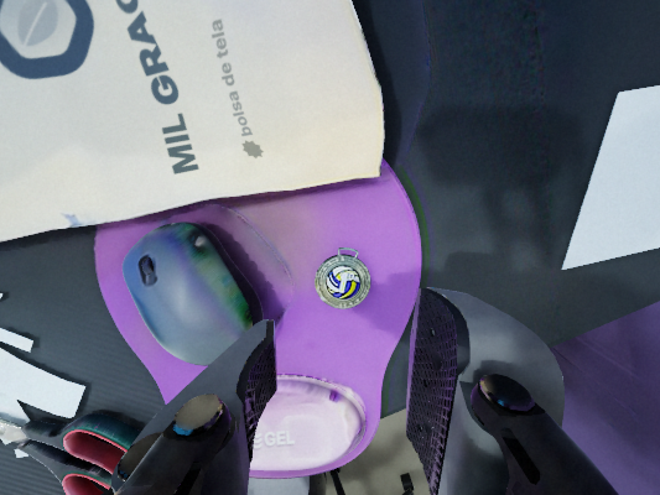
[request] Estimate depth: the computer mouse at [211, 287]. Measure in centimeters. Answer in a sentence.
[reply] The computer mouse at [211, 287] appears at a camera distance of 12.8 centimeters.
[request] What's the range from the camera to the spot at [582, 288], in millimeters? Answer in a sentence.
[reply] In camera coordinates, the spot at [582, 288] has a depth of 150 millimeters.
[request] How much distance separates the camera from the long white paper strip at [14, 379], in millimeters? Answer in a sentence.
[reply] Relative to the camera, the long white paper strip at [14, 379] sits at a depth of 167 millimeters.
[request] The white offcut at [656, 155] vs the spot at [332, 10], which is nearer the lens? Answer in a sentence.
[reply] Between the white offcut at [656, 155] and the spot at [332, 10], the lens is nearest to the spot at [332, 10].
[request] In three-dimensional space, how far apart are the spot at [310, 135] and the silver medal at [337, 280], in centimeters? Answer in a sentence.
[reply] The real-world distance between the spot at [310, 135] and the silver medal at [337, 280] is approximately 8.5 centimeters.
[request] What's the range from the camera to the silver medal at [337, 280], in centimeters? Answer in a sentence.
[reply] Looking through the camera, the silver medal at [337, 280] is about 15.0 centimeters away.
